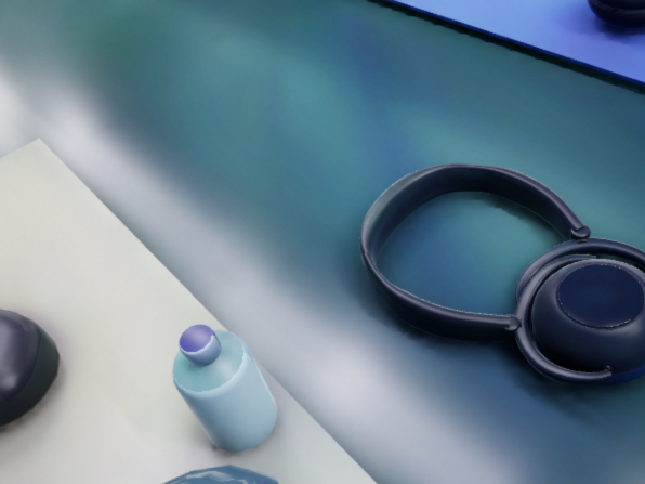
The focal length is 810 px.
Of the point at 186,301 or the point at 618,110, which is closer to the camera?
the point at 186,301

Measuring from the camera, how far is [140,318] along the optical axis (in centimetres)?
60.6

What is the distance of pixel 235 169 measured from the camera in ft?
2.354

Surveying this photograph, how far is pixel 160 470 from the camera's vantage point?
513 mm

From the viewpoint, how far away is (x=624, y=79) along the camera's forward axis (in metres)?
0.670

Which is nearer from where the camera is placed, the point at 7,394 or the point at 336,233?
the point at 7,394

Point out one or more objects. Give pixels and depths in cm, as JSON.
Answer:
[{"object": "small light blue bottle", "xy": [232, 370], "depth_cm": 46.4}]

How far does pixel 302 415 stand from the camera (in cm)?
51.7

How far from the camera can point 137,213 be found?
0.707 meters

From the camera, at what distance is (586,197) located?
1.978 ft

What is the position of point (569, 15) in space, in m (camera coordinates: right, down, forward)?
(0.224, -0.205, 0.740)

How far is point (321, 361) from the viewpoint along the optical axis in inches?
21.91

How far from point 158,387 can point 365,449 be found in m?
0.153

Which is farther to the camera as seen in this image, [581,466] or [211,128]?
[211,128]

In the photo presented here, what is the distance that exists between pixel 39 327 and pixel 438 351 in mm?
283

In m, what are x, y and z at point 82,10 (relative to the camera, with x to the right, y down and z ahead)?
(-0.295, -0.285, 0.992)

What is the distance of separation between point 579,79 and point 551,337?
11.59 inches

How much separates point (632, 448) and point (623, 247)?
5.54 inches
